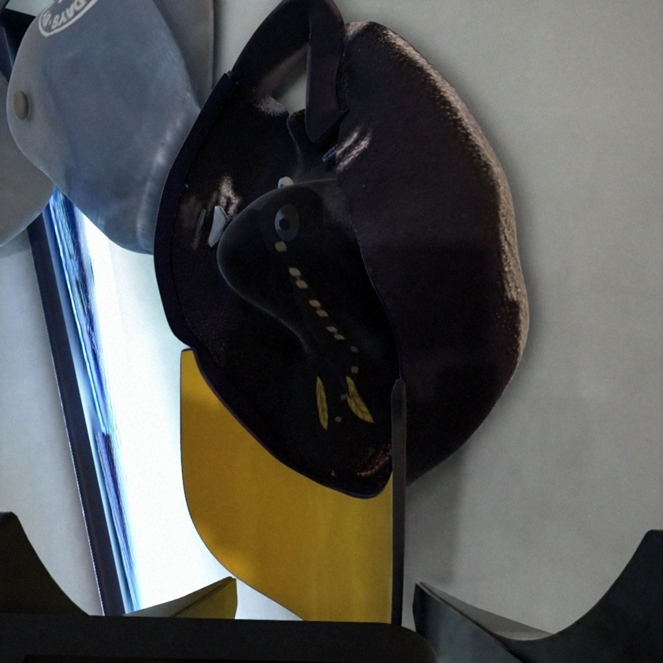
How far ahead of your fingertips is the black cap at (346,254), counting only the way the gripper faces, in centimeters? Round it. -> About 6 cm, forward only.
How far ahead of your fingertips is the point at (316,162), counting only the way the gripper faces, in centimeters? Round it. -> About 12 cm, forward only.
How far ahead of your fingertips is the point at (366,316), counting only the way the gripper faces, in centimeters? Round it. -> About 6 cm, forward only.
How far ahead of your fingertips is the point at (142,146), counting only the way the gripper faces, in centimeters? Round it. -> About 15 cm, forward only.
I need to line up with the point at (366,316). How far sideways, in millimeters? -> Just about 14 mm right.
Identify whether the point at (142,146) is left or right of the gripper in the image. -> Left, as far as I can tell.
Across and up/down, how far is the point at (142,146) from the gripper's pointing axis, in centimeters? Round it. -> To center the point at (142,146) on the tool axis, the gripper moves 10 cm left and 12 cm up.
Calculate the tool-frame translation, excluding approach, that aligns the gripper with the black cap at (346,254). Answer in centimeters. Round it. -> The gripper should go 1 cm right and 9 cm up.
